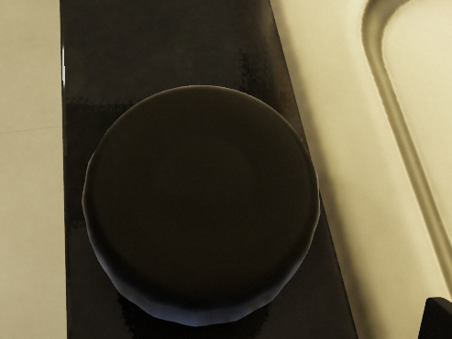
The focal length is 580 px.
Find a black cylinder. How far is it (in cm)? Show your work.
Position in the image: (184, 237)
Endpoints: (132, 302), (267, 105)
Apparent size = sqrt((267 - 132)**2 + (302 - 105)**2) = 239 px
Real size ~ 5.1 cm
Distance from the camera = focal length * real size / apparent size = 580 * 5.1 / 239 = 12.4 cm
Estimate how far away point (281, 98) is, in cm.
19.7
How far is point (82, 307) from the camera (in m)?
0.16
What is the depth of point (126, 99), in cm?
19.4
